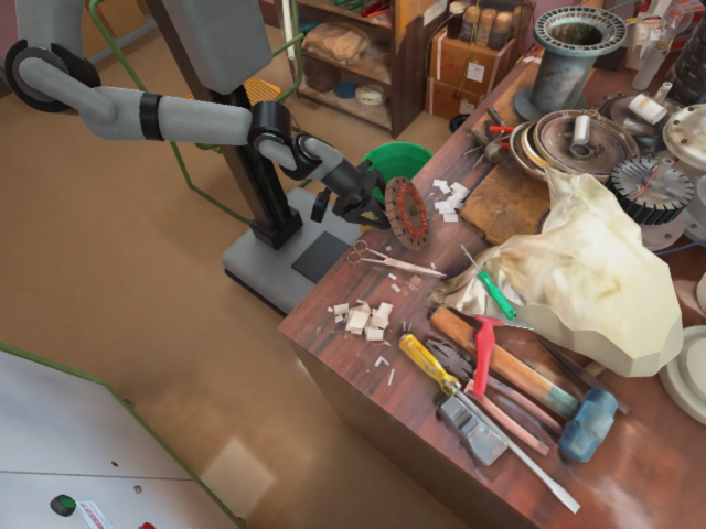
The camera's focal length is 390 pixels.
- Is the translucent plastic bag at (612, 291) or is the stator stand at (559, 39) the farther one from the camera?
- The stator stand.
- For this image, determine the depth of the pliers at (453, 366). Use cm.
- Around 58.2 cm.
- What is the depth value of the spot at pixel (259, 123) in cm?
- Around 55.0 cm.
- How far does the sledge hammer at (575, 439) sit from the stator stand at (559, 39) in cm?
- Around 76.7 cm.
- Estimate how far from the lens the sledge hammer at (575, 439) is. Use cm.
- Around 49.2 cm.
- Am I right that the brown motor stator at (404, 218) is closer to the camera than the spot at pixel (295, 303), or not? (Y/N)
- Y.
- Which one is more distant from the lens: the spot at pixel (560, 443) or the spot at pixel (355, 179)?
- The spot at pixel (355, 179).
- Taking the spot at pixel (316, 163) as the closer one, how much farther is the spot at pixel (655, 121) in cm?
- Around 13.0 cm.
